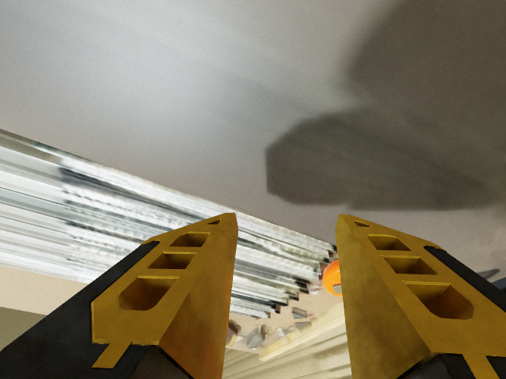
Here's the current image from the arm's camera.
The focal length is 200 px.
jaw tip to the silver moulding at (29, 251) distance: 32.5 centimetres
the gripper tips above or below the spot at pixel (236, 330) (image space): above
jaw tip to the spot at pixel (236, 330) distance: 42.5 centimetres
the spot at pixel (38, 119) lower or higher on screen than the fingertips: higher
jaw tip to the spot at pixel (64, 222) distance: 24.2 centimetres
